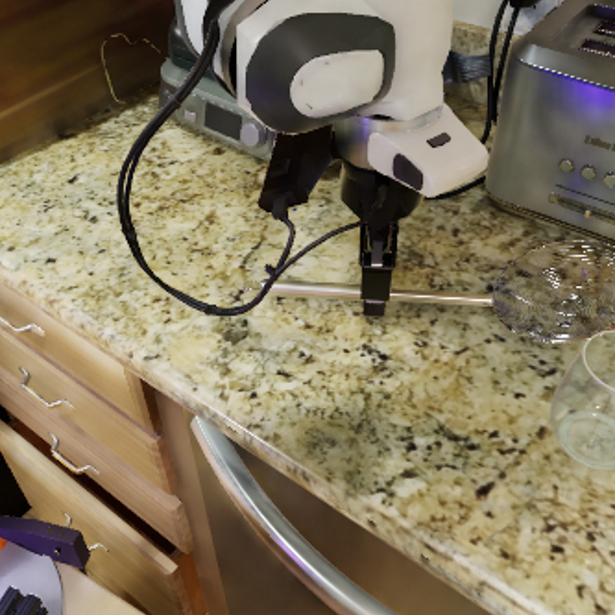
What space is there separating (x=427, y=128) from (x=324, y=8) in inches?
5.37

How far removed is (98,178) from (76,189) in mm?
33

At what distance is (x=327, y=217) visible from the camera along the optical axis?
849mm

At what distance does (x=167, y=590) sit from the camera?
112.2 cm

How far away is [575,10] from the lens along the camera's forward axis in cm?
77.8

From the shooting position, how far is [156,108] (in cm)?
104.3

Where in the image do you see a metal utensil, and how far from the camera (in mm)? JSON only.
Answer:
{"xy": [431, 298], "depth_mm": 723}

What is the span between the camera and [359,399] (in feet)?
2.149

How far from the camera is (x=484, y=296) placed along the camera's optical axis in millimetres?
718

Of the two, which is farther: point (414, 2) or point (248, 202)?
point (248, 202)

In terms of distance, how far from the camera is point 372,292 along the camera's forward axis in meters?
0.655

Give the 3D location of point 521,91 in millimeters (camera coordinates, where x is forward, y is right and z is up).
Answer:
(736, 218, 221)

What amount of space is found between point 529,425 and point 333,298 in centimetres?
22.6

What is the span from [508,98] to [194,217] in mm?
376

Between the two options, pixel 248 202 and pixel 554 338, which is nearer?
pixel 554 338

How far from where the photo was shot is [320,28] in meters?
0.465

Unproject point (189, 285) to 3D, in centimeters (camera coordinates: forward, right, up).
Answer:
(76.8, -12.7, 2.4)

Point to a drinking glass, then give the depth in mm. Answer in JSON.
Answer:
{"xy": [606, 423], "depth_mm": 541}
